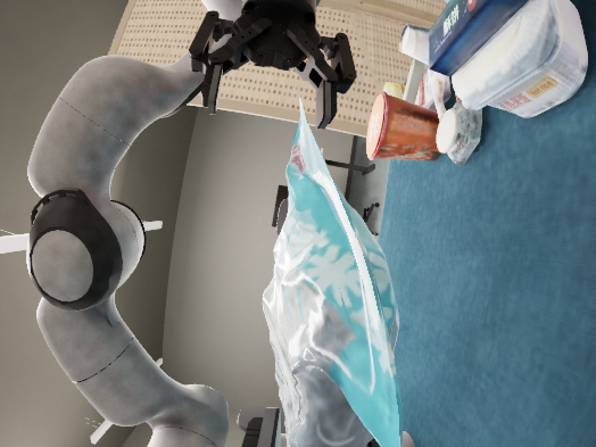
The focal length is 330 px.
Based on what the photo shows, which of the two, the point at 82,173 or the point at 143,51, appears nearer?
the point at 82,173

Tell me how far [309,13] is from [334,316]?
0.30 m

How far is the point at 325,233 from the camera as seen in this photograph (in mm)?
105

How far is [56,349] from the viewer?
0.963 ft

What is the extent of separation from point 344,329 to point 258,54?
25.5 cm

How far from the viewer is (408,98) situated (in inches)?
23.72

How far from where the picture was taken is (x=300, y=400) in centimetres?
10.0

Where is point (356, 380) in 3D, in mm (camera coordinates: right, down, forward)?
(14, 38, 72)

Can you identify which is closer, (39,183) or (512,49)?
(512,49)

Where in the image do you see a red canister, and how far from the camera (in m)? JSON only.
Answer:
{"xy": [407, 117], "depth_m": 0.481}

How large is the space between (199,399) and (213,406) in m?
0.03

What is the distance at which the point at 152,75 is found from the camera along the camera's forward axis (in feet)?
1.05

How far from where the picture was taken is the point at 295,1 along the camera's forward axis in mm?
253

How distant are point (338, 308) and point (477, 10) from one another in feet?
0.93

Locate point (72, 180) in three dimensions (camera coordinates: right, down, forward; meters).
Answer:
(-0.235, -0.043, 0.285)

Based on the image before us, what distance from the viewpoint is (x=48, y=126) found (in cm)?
27.0

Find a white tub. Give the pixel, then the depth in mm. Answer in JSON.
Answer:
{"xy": [512, 72], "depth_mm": 219}

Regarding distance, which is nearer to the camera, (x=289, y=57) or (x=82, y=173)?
(x=289, y=57)

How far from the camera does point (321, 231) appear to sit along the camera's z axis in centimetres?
10.8

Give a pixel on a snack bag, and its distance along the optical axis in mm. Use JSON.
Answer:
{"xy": [334, 355], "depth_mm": 80}
